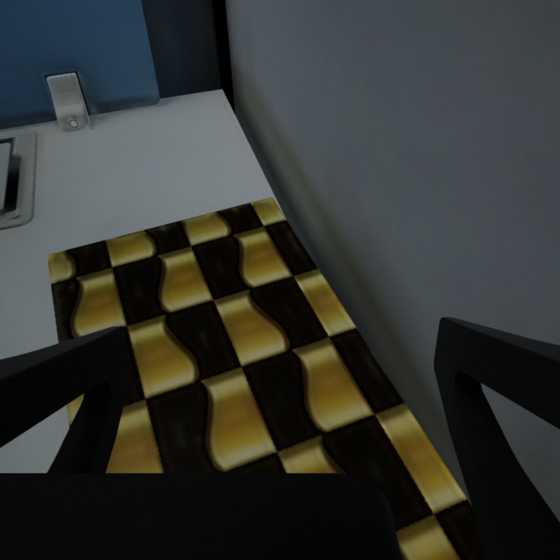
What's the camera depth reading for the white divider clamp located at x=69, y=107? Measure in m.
0.528 m
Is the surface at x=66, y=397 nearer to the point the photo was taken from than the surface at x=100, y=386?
Yes
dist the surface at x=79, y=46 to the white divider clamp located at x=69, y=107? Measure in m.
0.059 m
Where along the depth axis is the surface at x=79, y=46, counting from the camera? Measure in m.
0.508 m
